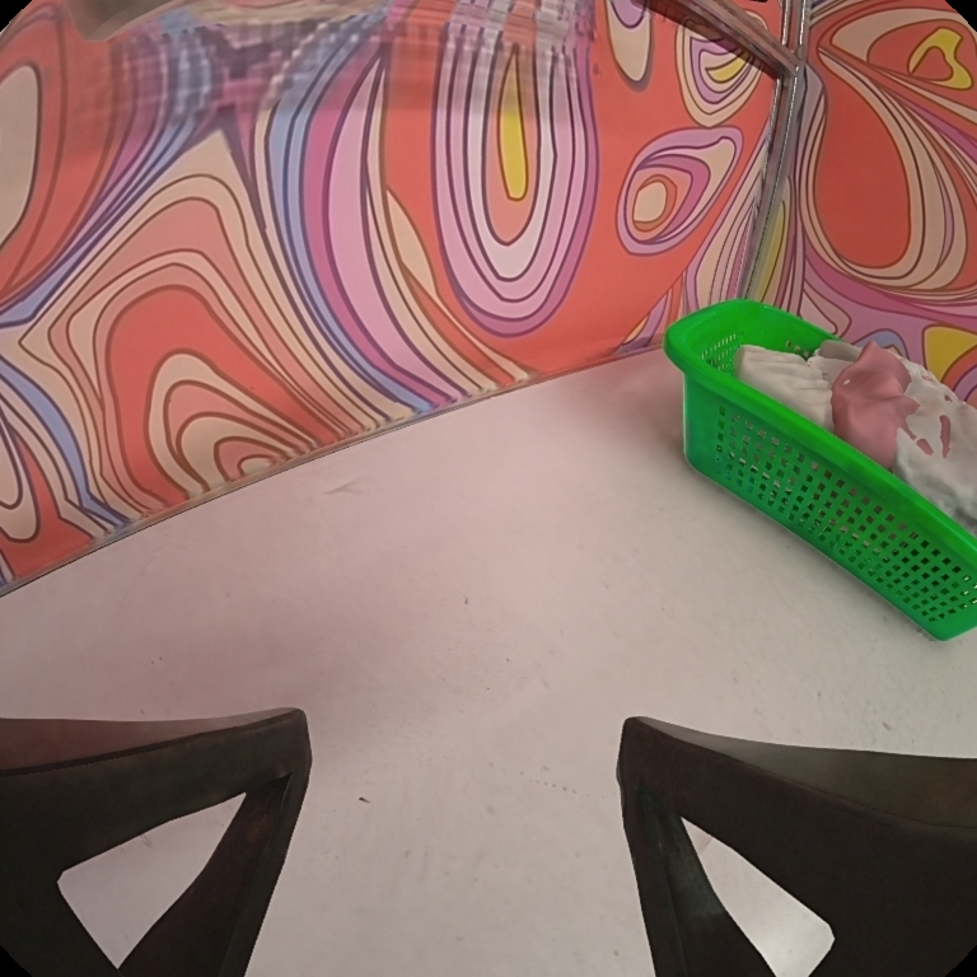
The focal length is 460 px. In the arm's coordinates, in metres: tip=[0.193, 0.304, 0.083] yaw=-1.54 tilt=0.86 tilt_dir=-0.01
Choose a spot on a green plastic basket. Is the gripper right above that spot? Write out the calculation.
Green plastic basket: pixel (821, 447)
Going straight down, the gripper lands at: (462, 822)
Offset right in the image: about 0.201 m
Offset up in the image: about 0.159 m
Image right, in the arm's axes = (cos(yaw), sin(yaw)) = (cos(-1.54), sin(-1.54)) = (0.031, -1.000)
Image up, in the arm's axes = (-sin(yaw), cos(yaw)) = (1.000, 0.031)
Move = offset right * image right + offset up * image up = 0.201 * (0.031, -1.000) + 0.159 * (1.000, 0.031) = (0.165, -0.196) m
New position = tip + move = (0.193, 0.304) + (0.165, -0.196) = (0.358, 0.108) m
Distance to move = sqrt(0.165^2 + (-0.196)^2) = 0.256 m
Lined up (within 0.02 m)? 0.256 >= 0.02, so no
